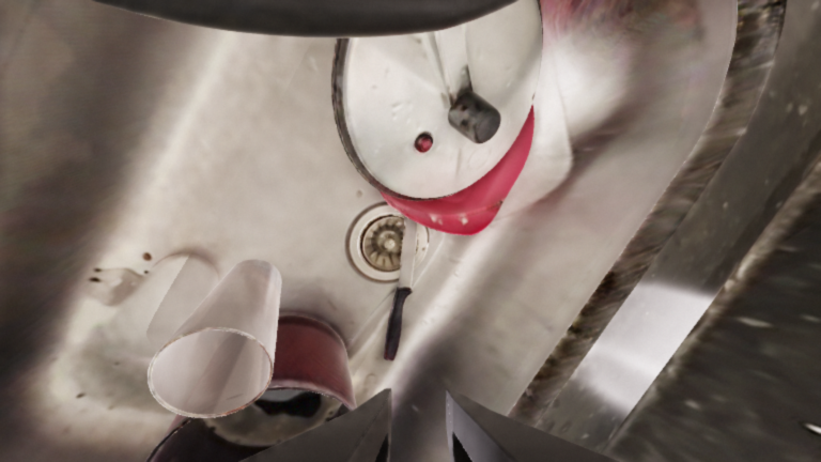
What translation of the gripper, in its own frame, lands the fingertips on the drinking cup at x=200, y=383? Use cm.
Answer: left 14.2, down 3.4, forward 7.6
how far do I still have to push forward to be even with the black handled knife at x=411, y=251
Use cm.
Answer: 20.4
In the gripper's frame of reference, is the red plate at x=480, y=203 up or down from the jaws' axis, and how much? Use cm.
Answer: up 9.9
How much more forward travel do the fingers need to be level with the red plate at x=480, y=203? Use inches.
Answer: 7.9
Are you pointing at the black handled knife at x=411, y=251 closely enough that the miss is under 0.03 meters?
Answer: No.
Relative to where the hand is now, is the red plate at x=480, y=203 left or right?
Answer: right
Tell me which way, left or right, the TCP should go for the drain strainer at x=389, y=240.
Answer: left
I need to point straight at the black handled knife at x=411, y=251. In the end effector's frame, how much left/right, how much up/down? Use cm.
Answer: left 0.3, up 4.4
